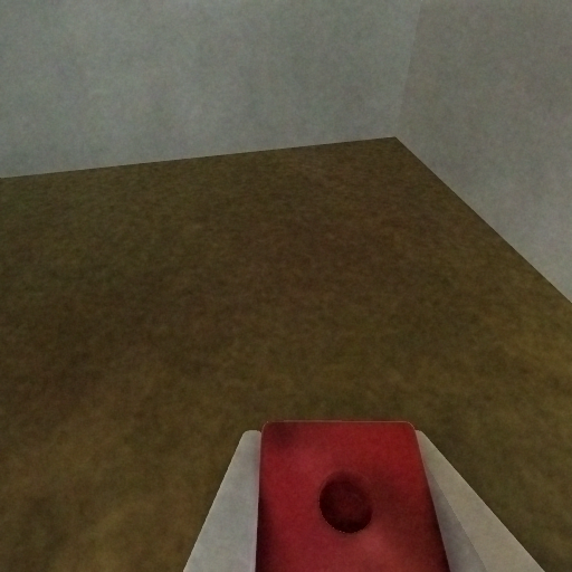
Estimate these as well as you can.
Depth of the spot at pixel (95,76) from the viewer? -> 10.2 inches
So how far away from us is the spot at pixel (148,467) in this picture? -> 5.5 inches
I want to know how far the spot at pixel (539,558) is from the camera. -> 4.7 inches
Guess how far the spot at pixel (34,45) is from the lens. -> 9.4 inches
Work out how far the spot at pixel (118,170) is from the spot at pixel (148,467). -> 9.0 inches
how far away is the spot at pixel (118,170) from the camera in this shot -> 11.6 inches
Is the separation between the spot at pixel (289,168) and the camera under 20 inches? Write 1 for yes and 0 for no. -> 1
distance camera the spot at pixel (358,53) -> 11.3 inches
